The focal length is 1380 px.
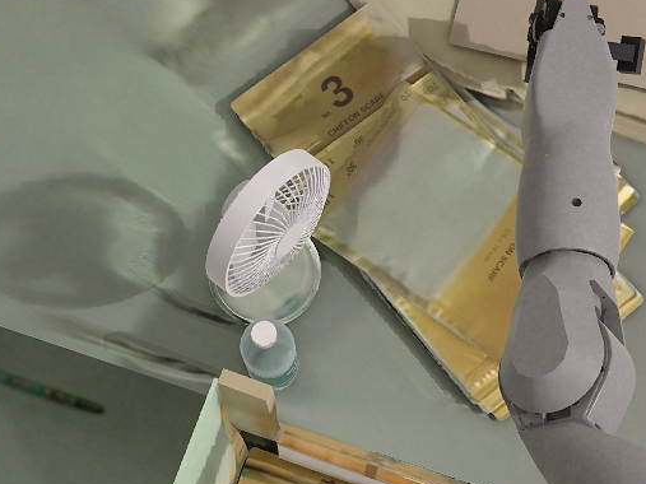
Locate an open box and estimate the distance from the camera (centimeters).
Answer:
(242, 394), 146.2 centimeters

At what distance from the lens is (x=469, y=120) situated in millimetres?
1789

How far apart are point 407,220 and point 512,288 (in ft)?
0.52

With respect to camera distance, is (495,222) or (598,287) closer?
(598,287)

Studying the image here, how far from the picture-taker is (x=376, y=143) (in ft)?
5.83

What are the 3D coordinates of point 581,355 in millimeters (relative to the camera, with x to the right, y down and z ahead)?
(235, 104, 1251)

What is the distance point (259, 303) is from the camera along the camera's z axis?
1.73 meters

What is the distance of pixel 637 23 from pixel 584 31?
0.38 meters

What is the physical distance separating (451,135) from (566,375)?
59.2 centimetres

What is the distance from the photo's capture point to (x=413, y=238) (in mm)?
1735

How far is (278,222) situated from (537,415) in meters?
0.36

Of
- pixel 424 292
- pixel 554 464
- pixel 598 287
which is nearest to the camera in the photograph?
pixel 554 464

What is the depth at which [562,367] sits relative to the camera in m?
1.25

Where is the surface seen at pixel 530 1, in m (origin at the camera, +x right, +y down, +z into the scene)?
(0.277, -0.320, 1.836)

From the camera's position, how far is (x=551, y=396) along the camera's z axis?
4.111 ft

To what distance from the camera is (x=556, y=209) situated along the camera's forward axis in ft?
4.43

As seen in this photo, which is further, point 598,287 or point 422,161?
point 422,161

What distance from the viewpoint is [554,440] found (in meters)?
1.23
